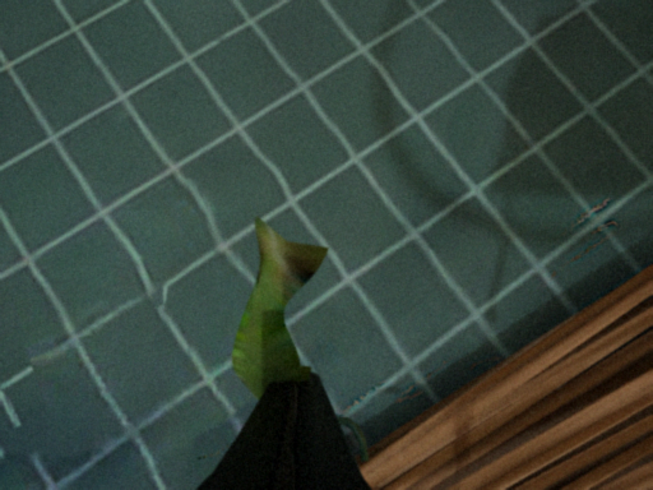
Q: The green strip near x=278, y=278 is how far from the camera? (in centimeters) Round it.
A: The camera is 8 cm from the green strip near x=278, y=278.
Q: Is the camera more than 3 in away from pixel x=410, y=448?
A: Yes
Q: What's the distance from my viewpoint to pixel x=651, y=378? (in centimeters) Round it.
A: About 20 cm from the camera.
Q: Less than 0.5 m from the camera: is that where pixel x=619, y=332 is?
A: Yes
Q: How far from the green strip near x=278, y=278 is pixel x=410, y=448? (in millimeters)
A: About 142 mm apart.
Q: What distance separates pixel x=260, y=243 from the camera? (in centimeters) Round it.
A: Roughly 8 cm from the viewpoint.
